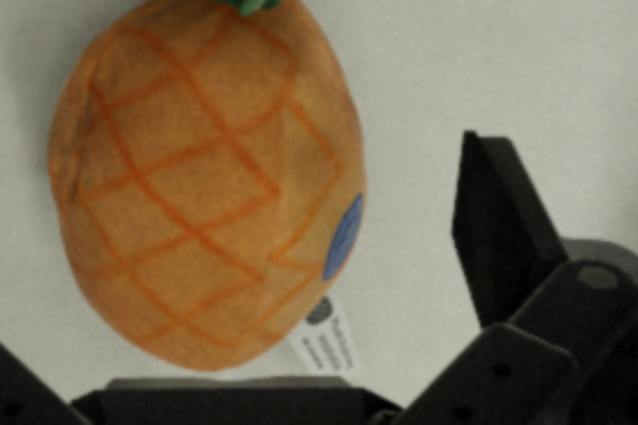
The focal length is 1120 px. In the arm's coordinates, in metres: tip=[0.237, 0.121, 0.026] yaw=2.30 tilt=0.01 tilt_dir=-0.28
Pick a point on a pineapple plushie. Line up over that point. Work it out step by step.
Pineapple plushie: pixel (216, 68)
Going straight down, the gripper lands at: (214, 31)
Offset right in the image ≈ 0.000 m
Offset up in the image ≈ -0.006 m
Image right, in the arm's axes = (cos(yaw), sin(yaw)) = (cos(2.30), sin(2.30)) = (-0.666, 0.746)
Image up, in the arm's axes = (-sin(yaw), cos(yaw)) = (-0.746, -0.666)
Move = offset right × image right + offset up × image up = 0.000 × (-0.666, 0.746) + (-0.006) × (-0.746, -0.666) = (0.004, 0.004) m
New position = tip + move = (0.237, 0.121) + (0.004, 0.004) = (0.241, 0.125) m
Length of the move = √(0.004² + 0.004²) = 0.006 m
Already lined up (within 0.02 m)? 0.006 < 0.02, so yes
